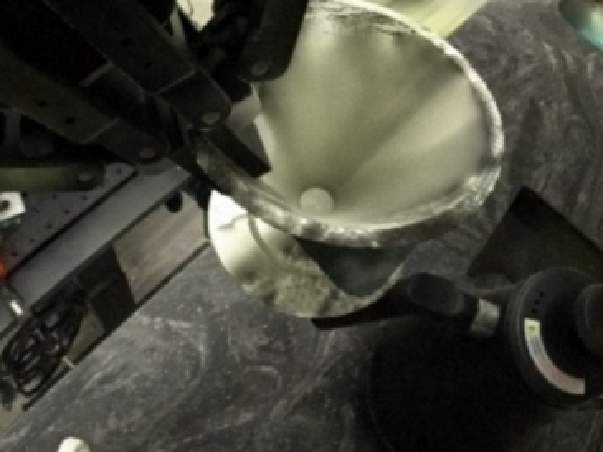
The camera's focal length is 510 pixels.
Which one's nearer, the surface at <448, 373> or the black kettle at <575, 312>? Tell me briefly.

the black kettle at <575, 312>

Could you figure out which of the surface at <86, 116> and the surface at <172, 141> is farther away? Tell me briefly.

The surface at <172, 141> is more distant.

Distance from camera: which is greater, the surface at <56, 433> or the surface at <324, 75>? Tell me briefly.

The surface at <56, 433> is the more distant one.

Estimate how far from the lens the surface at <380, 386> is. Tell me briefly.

35 centimeters or so.

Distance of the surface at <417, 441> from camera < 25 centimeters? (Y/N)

N.

